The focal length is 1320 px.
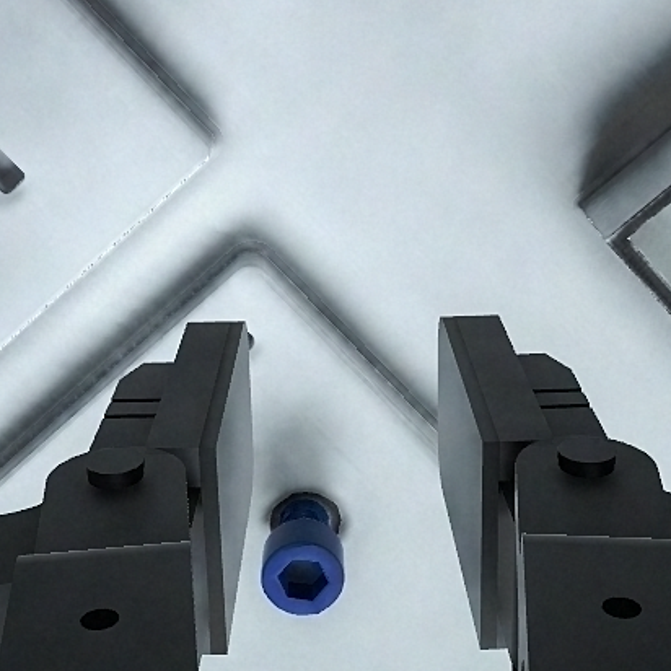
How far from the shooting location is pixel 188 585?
8.9 centimetres

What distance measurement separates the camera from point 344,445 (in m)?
0.216

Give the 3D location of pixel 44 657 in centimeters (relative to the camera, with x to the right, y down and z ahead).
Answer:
(-1.8, 1.9, 8.1)

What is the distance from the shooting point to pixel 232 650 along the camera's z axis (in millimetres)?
230

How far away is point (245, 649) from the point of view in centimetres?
23.0

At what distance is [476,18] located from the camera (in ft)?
0.658

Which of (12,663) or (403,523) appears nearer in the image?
(12,663)

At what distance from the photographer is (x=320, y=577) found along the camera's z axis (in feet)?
0.682

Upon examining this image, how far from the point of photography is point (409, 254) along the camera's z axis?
0.214 metres

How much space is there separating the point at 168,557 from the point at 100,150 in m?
0.118

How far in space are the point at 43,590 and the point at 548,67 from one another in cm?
13.9

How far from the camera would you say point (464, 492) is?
0.449 feet

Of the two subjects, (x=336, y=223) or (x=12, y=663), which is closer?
(x=12, y=663)

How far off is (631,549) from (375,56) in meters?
0.126

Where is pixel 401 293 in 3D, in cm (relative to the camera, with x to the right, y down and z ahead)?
(1.1, -0.7, 21.6)

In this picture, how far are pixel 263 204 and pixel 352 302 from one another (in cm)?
2.2

